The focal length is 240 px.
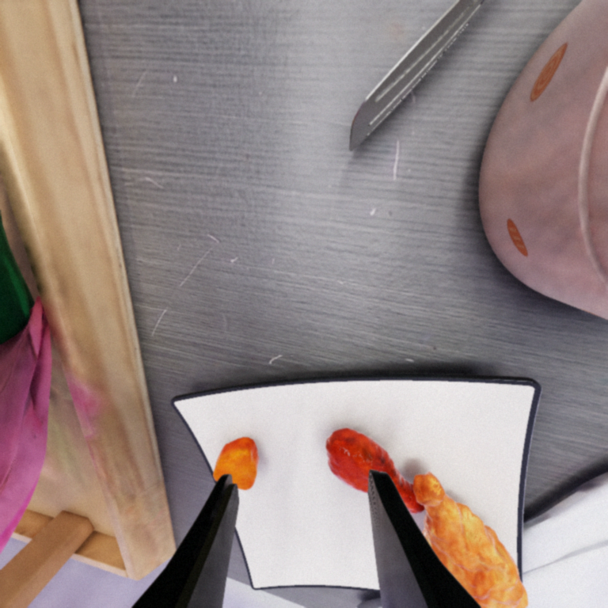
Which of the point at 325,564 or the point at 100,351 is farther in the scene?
the point at 325,564

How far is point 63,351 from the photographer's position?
6.39 inches

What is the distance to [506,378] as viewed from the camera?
115 millimetres

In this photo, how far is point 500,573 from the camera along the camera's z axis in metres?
0.133

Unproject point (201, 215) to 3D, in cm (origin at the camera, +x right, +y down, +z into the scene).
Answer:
(-6.3, -5.4, 14.6)

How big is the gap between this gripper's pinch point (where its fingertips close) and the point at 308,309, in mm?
96

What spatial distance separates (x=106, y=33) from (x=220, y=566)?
9.33 inches

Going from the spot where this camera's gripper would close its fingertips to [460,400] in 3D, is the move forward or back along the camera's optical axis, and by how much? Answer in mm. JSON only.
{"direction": "forward", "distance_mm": 46}

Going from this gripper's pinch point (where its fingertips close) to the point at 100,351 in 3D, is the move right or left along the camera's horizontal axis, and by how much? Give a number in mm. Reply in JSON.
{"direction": "left", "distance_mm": 148}

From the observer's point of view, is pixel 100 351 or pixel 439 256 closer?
pixel 439 256

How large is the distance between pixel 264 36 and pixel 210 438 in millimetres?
246

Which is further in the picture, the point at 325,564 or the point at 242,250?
the point at 325,564

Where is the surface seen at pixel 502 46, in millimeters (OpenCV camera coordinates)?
(82, -106, 98)

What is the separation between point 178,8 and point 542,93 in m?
0.162

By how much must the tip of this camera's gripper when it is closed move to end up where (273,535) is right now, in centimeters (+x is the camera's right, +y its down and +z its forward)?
(-2.7, 13.7, 12.9)

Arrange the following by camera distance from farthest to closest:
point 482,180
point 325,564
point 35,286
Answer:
point 325,564 > point 35,286 > point 482,180

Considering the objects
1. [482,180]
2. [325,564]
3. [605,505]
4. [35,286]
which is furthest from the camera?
[325,564]

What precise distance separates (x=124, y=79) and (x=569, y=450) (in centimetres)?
34.1

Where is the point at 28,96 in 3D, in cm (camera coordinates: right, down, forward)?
(-14.0, -10.5, 12.0)

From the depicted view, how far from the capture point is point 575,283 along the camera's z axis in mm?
80

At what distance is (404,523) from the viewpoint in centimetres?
6.3

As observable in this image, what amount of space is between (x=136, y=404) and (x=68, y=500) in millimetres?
215

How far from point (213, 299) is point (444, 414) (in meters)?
0.161

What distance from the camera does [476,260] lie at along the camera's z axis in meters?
0.124

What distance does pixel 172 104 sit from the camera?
129 mm

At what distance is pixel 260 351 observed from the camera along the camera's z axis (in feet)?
0.556

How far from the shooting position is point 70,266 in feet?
0.488
